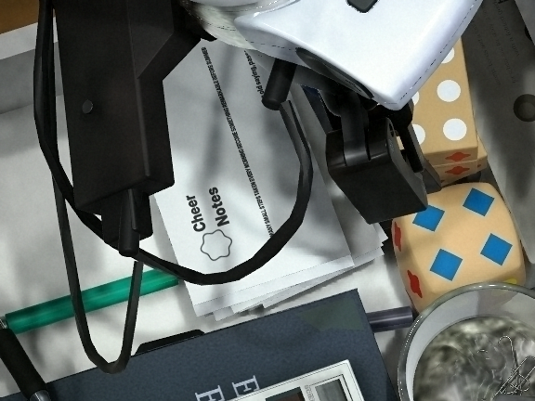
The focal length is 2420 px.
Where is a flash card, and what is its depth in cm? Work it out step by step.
Pixel: (204, 310)
Endpoints: (194, 310), (352, 260)
Apparent span = √((352 - 194)² + (310 - 260)²) = 166 px
Real span ≈ 7.7 cm
Distance from the camera = focal length × real span / apparent span = 2420 × 7.7 / 166 = 112.3 cm
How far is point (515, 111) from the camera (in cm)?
114.4
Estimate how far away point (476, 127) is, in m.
1.141
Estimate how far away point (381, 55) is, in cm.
88.2
